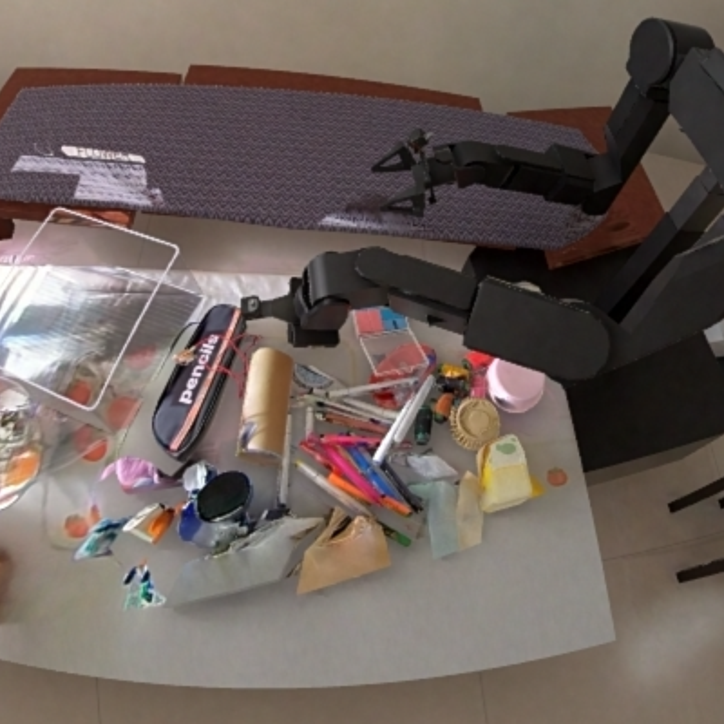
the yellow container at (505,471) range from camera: 74.8 cm
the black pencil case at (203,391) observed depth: 74.9 cm
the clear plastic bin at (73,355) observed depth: 80.2 cm
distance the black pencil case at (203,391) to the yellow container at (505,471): 43.9 cm
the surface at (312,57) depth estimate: 161.2 cm
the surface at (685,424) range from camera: 107.9 cm
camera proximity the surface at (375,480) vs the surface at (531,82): the surface at (375,480)
